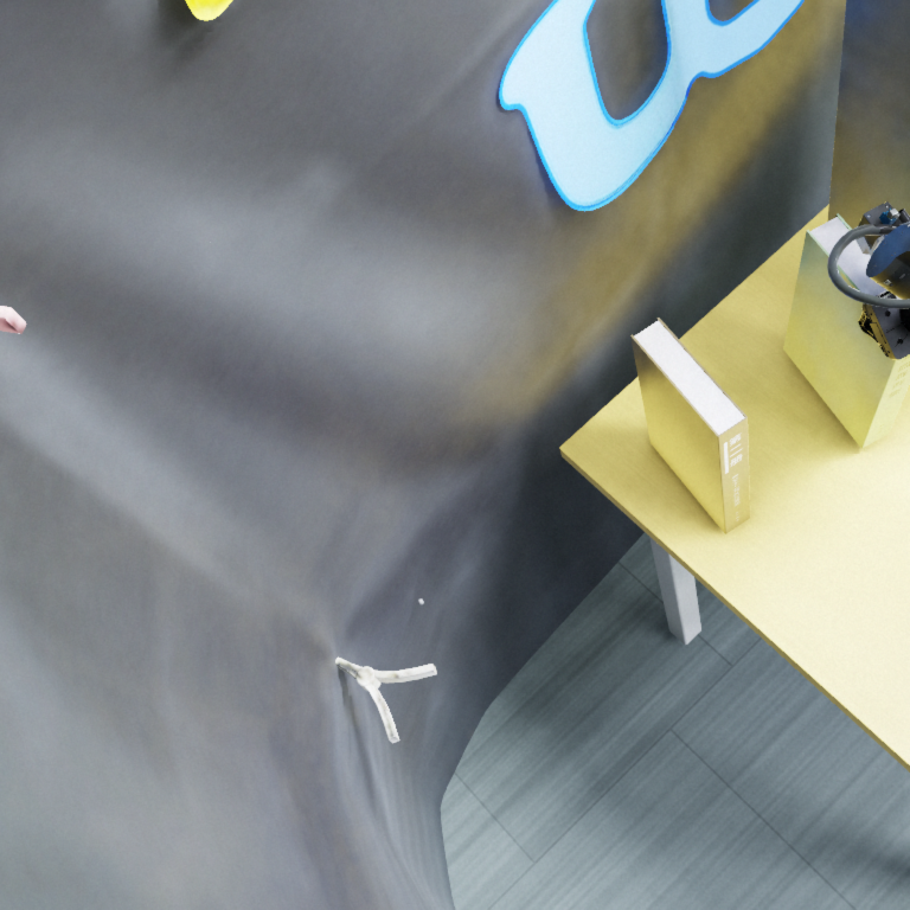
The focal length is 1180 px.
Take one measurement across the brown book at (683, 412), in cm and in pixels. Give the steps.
True size ≈ 22.4 cm
Endpoints: (632, 349), (749, 492)
Size in pixels = √((749 − 632)² + (492 − 349)²) = 185 px
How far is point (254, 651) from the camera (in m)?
1.047
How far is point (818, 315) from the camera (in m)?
1.379
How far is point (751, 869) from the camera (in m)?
1.986
